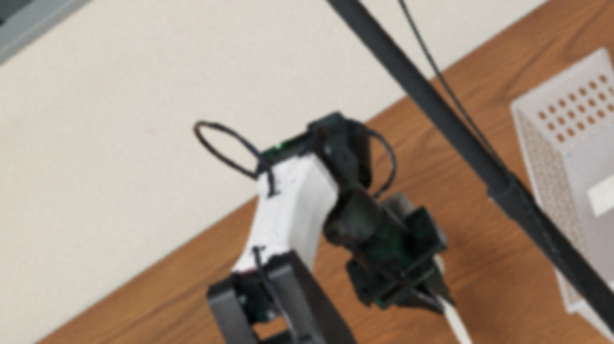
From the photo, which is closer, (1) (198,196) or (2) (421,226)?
(2) (421,226)

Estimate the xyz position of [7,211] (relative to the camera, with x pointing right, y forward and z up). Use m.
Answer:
(-0.359, 3.241, -0.047)

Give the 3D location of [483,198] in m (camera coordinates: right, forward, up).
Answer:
(0.199, 3.055, -0.030)

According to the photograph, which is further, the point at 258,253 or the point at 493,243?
the point at 493,243

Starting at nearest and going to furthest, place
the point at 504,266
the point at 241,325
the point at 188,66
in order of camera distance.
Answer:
the point at 241,325
the point at 504,266
the point at 188,66

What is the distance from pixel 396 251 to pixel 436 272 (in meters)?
0.05

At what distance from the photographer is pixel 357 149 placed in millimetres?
2667

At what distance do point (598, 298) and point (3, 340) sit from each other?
3.770 feet

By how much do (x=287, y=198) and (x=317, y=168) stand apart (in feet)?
0.20

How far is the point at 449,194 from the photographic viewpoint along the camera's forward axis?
10.150 ft

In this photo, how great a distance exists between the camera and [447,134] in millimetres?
2277

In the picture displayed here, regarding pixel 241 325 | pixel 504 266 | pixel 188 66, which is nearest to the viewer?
pixel 241 325

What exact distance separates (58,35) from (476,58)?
50.0 cm

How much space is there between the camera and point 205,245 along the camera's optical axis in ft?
10.82

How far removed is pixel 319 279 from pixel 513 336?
0.32 m

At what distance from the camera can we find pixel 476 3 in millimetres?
3186

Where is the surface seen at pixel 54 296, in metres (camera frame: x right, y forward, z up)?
(-0.312, 3.336, -0.153)

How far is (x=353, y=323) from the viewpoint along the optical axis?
10.019 feet

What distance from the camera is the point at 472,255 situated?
3.01 meters

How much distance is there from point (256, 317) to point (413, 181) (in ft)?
2.43

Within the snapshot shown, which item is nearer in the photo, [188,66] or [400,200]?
[400,200]

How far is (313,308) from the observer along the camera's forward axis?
237.9cm

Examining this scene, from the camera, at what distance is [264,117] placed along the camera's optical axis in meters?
3.23
